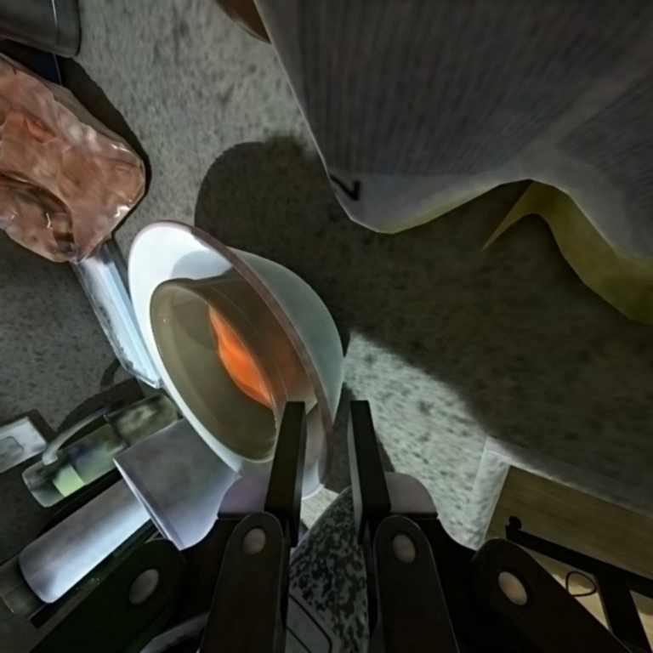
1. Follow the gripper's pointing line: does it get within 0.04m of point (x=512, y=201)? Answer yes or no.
no
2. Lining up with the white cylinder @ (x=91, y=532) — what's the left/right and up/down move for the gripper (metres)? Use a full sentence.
The planar move that aligns the end effector with the white cylinder @ (x=91, y=532) is 0.296m left and 0.286m down.
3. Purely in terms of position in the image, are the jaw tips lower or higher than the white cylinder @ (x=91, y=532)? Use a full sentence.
In the image, the jaw tips appear higher than the white cylinder @ (x=91, y=532).
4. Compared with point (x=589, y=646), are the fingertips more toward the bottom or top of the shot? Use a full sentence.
The fingertips are closer to the top edge than point (x=589, y=646).
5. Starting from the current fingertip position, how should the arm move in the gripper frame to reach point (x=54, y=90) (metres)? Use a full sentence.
I can touch point (x=54, y=90) with my fingertips by moving 0.201m left, 0.155m up and 0.163m forward.
